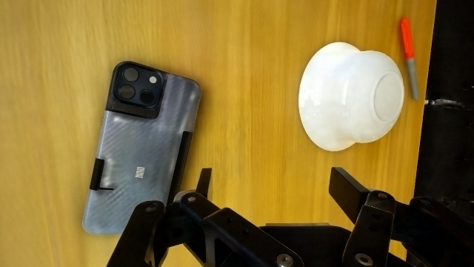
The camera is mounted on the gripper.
Fingers up or down in cam image for the white bowl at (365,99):
up
fingertip move to the phone (L/R, U/D, F/B) (millimetres):
left: 108, then up: 19, then forward: 22
gripper line to the pen at (412,70), vertical (wrist cam) (millimetres):
up: 80
